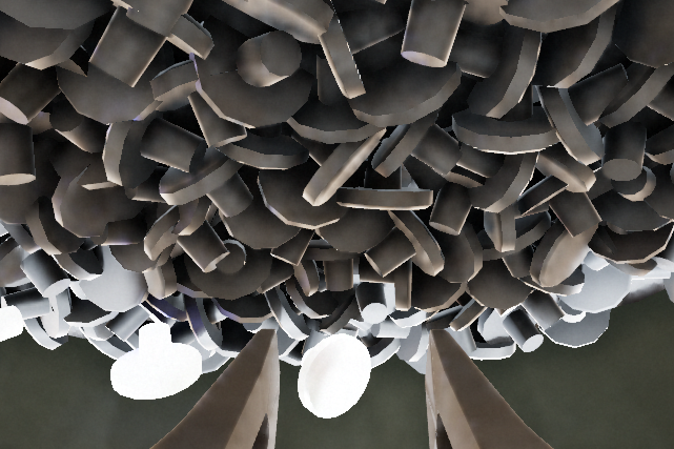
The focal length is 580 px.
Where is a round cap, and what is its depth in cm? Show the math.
Pixel: (330, 383)
Opposite edges: (326, 418), (341, 334)
Size in pixels = sqrt((341 - 326)^2 + (418 - 334)^2) = 85 px
Physical size: about 1.6 cm
Depth = focal length * physical size / size in pixels = 580 * 1.6 / 85 = 10.9 cm
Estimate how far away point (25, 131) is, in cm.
7.8
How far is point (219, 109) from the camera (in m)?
0.069
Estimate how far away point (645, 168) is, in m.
0.087
